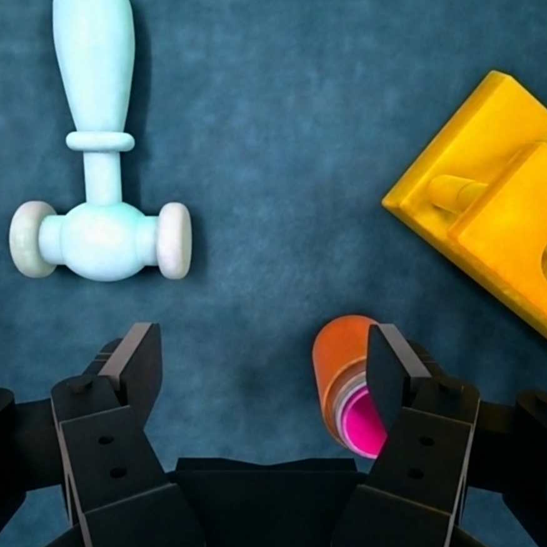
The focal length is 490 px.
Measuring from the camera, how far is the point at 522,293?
15.5cm

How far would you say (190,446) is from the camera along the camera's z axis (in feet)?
0.878

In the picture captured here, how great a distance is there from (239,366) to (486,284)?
129 mm

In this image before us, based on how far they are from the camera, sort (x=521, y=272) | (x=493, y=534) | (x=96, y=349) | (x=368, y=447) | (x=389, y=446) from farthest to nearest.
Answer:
(x=493, y=534), (x=96, y=349), (x=368, y=447), (x=521, y=272), (x=389, y=446)

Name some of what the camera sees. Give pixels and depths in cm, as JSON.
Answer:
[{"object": "light blue toy hammer", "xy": [93, 59], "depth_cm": 18.6}, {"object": "white cup", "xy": [357, 384], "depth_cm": 19.2}]

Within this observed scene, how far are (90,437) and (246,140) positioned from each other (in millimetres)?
170

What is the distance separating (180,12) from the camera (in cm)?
20.9

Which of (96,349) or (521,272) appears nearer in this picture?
(521,272)

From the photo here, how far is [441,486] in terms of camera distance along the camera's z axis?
0.071 m

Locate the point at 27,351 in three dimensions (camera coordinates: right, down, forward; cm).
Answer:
(-12.7, 4.0, 25.2)

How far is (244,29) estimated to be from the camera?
21.1cm

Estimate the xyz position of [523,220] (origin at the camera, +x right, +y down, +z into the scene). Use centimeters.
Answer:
(7.5, -1.6, 14.8)

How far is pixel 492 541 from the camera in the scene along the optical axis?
286mm

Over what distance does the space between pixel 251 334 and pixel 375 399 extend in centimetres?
11.4

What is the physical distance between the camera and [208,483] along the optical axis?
0.079 meters

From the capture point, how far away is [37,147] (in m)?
0.224

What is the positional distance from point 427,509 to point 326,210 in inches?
7.10

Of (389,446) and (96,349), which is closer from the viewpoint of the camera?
(389,446)
